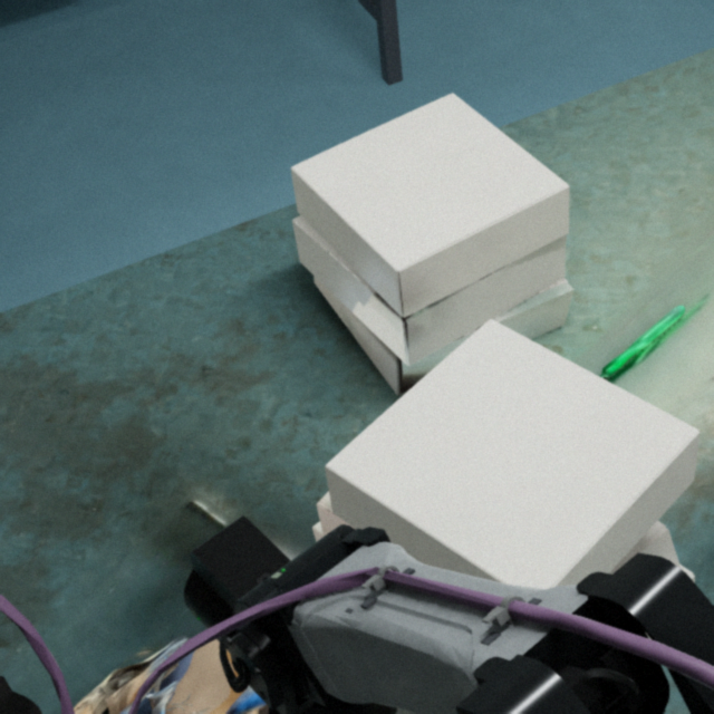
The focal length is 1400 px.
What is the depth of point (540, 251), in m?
1.150
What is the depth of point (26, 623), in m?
0.786
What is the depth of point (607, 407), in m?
0.886
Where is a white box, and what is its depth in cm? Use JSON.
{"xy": [470, 215], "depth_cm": 110.3}
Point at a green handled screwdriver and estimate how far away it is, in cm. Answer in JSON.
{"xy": [642, 344], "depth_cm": 119.0}
